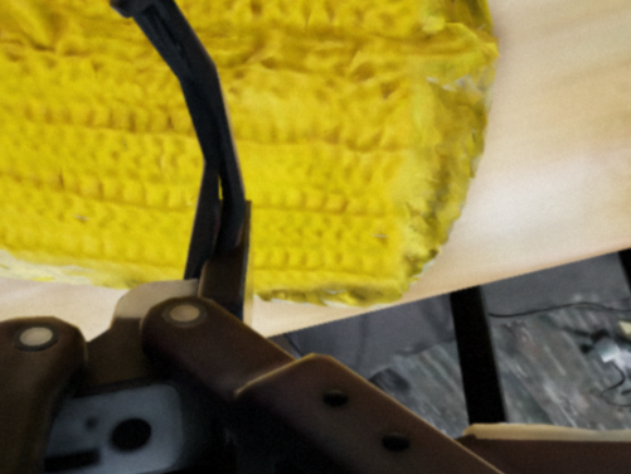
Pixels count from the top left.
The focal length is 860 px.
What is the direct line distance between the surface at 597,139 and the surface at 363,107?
About 7.9 cm.

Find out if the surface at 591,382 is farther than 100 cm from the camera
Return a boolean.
True

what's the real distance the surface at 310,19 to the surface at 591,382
About 179.0 cm.

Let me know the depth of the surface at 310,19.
About 24.5 cm.

